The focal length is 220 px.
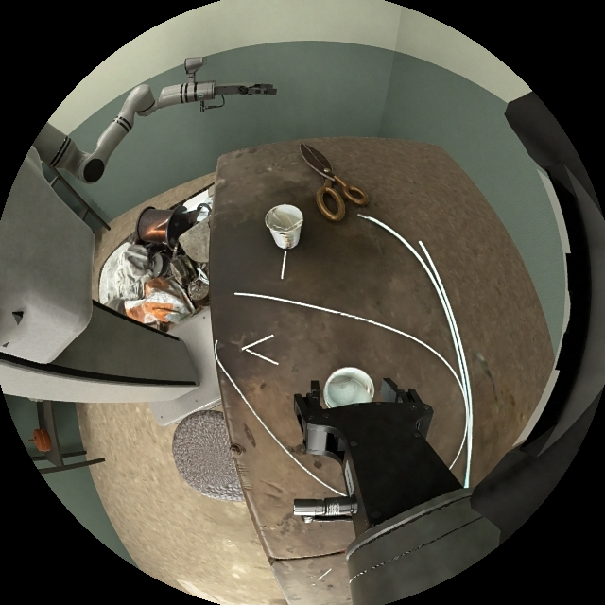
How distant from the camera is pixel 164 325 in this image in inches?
42.98

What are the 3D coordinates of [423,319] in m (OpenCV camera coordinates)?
(0.174, 0.025, 0.275)

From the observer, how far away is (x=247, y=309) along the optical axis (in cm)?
28.7

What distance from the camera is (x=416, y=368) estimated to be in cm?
25.3

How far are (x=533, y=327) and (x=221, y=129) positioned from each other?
2022 millimetres

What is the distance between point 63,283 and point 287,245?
319 millimetres

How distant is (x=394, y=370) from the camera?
0.254 meters

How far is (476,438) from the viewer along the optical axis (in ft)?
0.677

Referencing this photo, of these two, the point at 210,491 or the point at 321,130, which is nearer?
the point at 210,491

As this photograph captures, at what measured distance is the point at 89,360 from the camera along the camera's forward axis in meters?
0.280

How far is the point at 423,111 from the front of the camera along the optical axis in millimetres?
835

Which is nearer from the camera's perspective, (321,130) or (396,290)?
(396,290)

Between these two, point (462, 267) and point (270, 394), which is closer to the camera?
point (270, 394)

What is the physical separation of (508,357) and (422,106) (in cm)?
154.1

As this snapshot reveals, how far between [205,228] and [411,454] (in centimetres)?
112.4

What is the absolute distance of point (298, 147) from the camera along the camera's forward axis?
1.381 feet

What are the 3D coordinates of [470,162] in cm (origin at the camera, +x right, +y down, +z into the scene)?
(88.4, -73.9, 71.8)

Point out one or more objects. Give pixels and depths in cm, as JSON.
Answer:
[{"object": "large copper wire spool", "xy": [169, 222], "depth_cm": 94.2}, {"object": "large scissors", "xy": [311, 156], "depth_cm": 38.8}]
